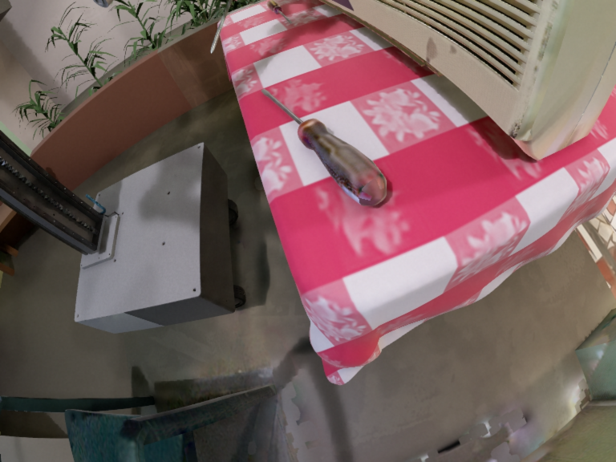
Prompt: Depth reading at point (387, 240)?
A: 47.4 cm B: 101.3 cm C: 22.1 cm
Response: C

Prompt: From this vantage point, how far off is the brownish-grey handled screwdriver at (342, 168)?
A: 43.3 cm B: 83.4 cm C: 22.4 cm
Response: C

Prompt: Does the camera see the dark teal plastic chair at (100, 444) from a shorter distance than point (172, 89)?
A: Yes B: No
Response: A

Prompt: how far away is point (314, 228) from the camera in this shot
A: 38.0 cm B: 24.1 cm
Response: B

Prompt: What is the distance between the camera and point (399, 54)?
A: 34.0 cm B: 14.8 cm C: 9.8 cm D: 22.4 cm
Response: A

